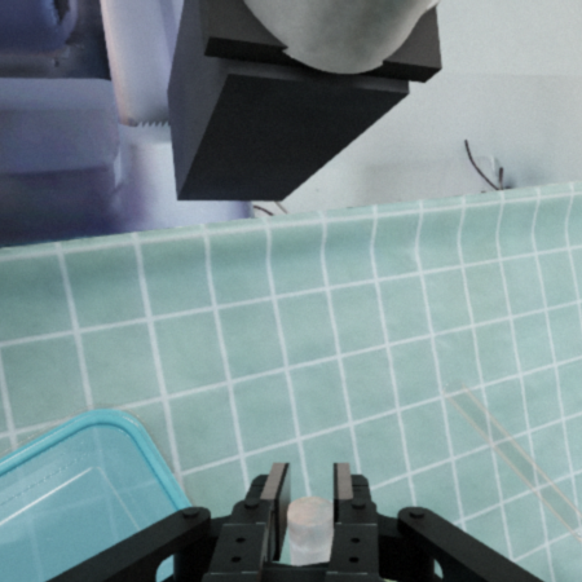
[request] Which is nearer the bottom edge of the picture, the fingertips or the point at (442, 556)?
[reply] the point at (442, 556)
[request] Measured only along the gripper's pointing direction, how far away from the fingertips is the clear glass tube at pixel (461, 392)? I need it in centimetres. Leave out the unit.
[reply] 16.3
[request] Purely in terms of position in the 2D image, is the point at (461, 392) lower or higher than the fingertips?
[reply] higher
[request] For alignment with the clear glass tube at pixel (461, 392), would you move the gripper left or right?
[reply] right
